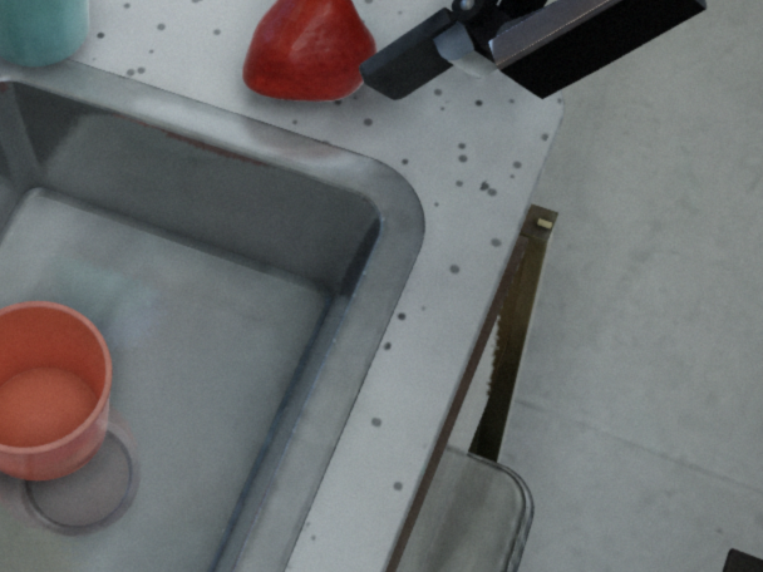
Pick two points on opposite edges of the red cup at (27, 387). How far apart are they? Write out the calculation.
Physical size ≈ 6.4 cm
Opposite edges: (17, 303), (39, 480)
Size in the image = √((39 − 17)² + (480 − 303)²) = 178 px
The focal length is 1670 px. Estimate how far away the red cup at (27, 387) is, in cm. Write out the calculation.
Distance = focal length × physical size / size in the image = 1670 × 6.4 / 178 = 60.0 cm
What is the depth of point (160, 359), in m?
0.62
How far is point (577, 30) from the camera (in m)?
0.49
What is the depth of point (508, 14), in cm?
51.5
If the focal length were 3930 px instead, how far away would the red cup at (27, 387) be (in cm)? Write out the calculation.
Distance = focal length × physical size / size in the image = 3930 × 6.4 / 178 = 141.3 cm
